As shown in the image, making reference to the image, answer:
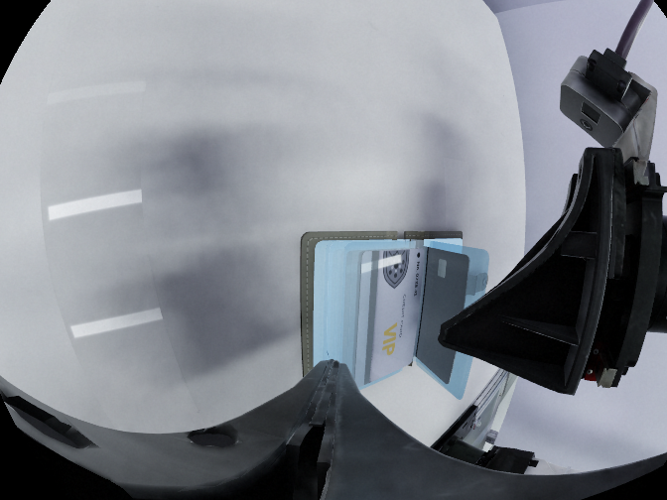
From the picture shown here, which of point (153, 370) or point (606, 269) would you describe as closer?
point (606, 269)

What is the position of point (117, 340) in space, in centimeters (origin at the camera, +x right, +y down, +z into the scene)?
(-9.4, 4.0, 8.4)

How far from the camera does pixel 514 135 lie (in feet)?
1.076

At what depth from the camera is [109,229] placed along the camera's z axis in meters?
0.080

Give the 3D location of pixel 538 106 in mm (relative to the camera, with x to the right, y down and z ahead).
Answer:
(385, -271, 341)

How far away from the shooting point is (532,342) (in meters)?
0.095

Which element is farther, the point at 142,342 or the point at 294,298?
the point at 294,298

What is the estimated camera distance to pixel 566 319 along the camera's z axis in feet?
0.272

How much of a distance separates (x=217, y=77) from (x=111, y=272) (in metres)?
0.095

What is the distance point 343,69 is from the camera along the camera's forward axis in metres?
0.133

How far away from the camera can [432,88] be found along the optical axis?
0.606 feet

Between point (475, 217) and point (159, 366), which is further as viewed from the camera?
point (475, 217)

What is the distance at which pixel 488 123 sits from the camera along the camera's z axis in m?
0.259

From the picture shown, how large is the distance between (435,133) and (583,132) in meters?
0.382

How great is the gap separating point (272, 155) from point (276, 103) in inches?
1.06

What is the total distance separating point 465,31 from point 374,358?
372 mm

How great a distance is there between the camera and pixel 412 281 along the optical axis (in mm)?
164
